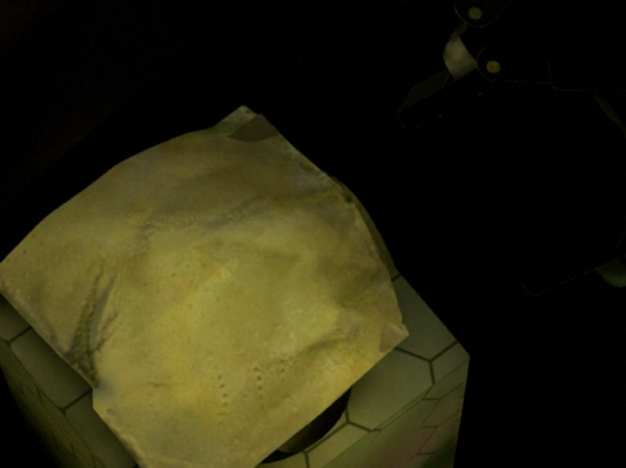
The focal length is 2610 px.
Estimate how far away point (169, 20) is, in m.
1.28
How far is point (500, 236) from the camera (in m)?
0.97
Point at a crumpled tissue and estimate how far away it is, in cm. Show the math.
Location: (165, 287)
Opposite edges: (111, 167), (314, 418)
Size in the image = √((314 − 111)² + (418 − 167)²) = 323 px
Real size ≈ 10.6 cm
Distance = focal length × real size ÷ size in the image = 2610 × 10.6 ÷ 323 = 85.7 cm
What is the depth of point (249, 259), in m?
0.81
